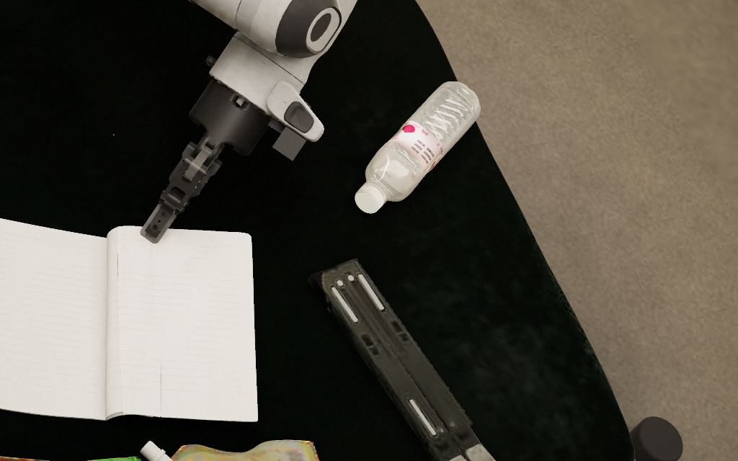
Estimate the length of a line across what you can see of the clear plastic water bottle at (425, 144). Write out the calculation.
Real size ~ 5.9 cm
Edge pixels: (402, 124), (441, 159)
Size in pixels = sqrt((441 - 402)**2 + (159 - 124)**2) = 52 px
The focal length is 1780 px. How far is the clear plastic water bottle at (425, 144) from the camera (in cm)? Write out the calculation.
Distance = focal length * real size / size in pixels = 1780 * 5.9 / 52 = 202.0 cm
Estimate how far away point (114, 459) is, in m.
1.677
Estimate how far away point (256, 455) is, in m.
1.752
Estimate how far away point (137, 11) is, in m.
2.031
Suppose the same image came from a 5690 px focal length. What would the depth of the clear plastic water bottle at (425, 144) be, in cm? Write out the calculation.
Distance = focal length * real size / size in pixels = 5690 * 5.9 / 52 = 645.6 cm
